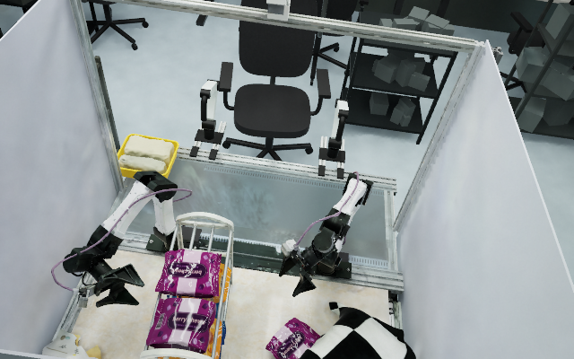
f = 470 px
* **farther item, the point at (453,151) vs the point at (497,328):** point at (453,151)
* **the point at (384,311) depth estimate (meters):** 1.77
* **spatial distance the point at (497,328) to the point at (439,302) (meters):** 0.39
